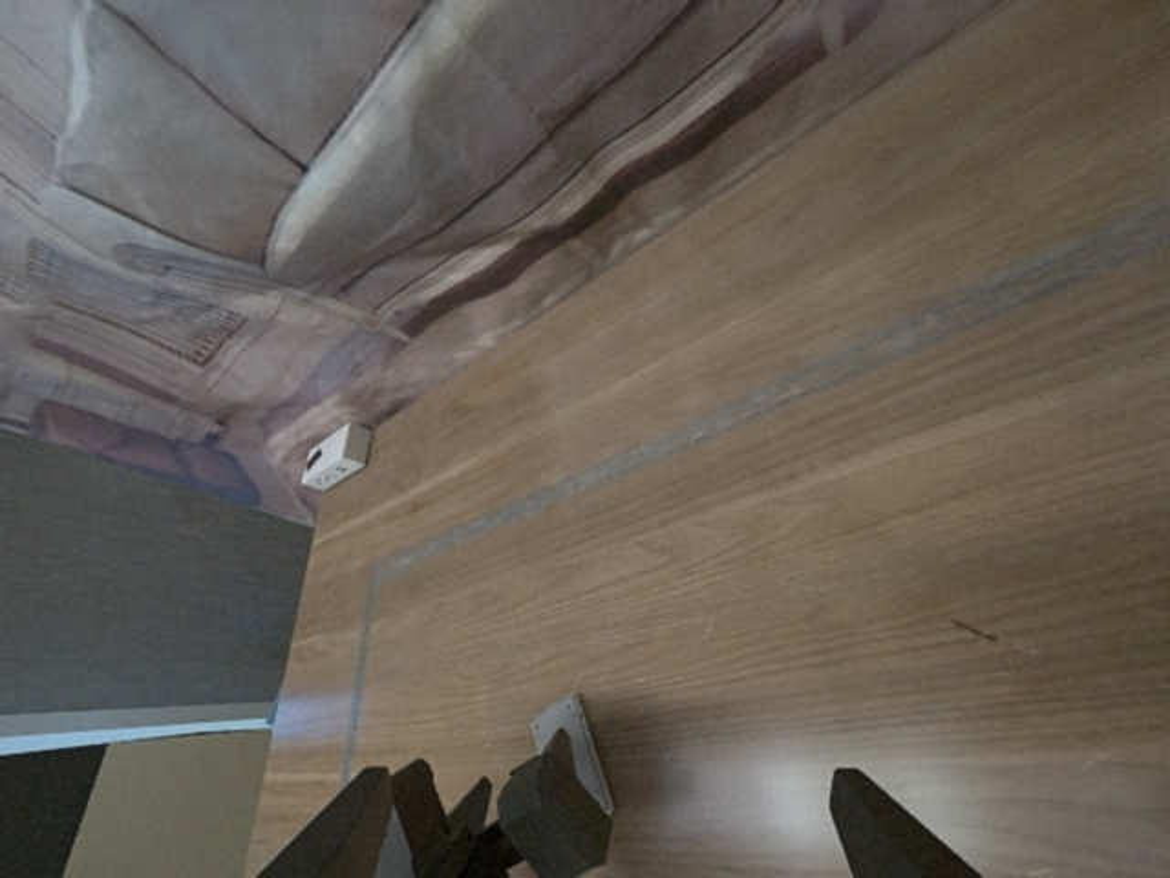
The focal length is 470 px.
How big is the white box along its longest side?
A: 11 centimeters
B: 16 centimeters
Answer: B
